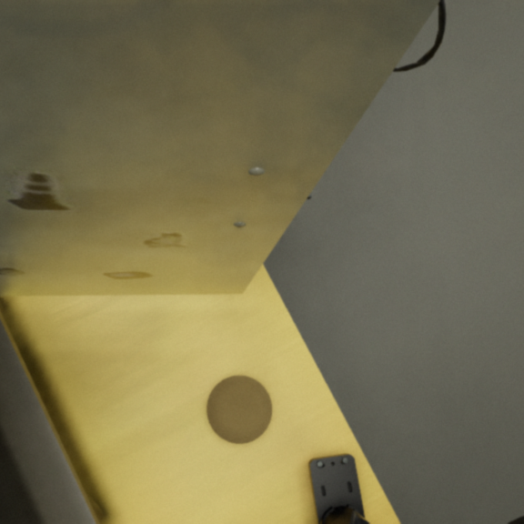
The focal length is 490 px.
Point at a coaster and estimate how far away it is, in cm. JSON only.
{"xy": [242, 408], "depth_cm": 77.0}
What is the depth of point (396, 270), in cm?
161.5
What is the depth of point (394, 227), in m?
1.645
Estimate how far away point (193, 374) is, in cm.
78.1
